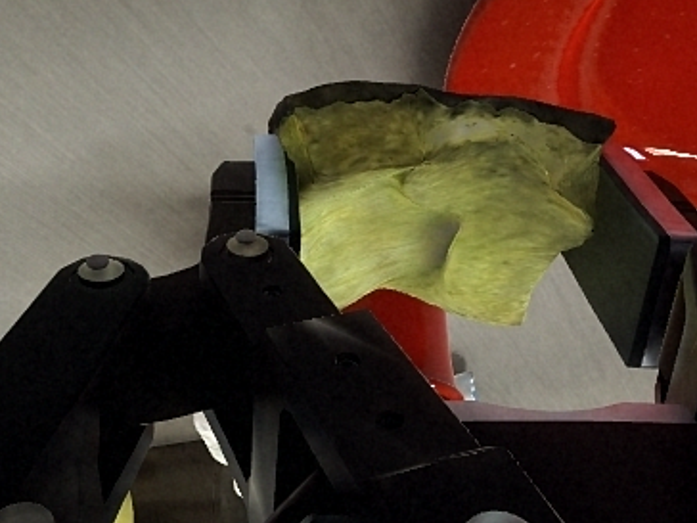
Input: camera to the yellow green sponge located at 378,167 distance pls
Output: That's 14.2 cm.
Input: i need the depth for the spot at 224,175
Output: 15.0 cm or so.
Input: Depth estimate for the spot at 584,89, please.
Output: Around 31.6 cm.
